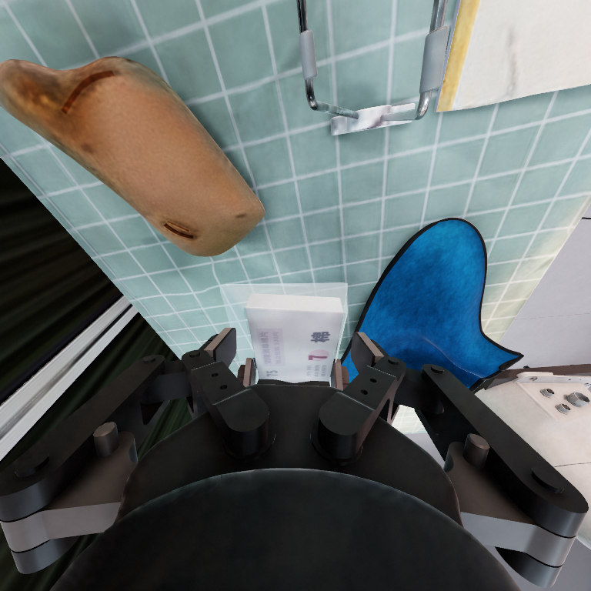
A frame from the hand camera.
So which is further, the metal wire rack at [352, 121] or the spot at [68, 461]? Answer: The metal wire rack at [352, 121].
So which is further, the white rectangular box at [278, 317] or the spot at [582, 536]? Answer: The spot at [582, 536].
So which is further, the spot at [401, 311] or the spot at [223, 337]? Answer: The spot at [401, 311].
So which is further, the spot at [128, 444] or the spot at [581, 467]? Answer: The spot at [581, 467].
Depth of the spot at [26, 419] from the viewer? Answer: 352 mm.
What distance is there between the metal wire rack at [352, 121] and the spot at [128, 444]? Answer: 234 mm.
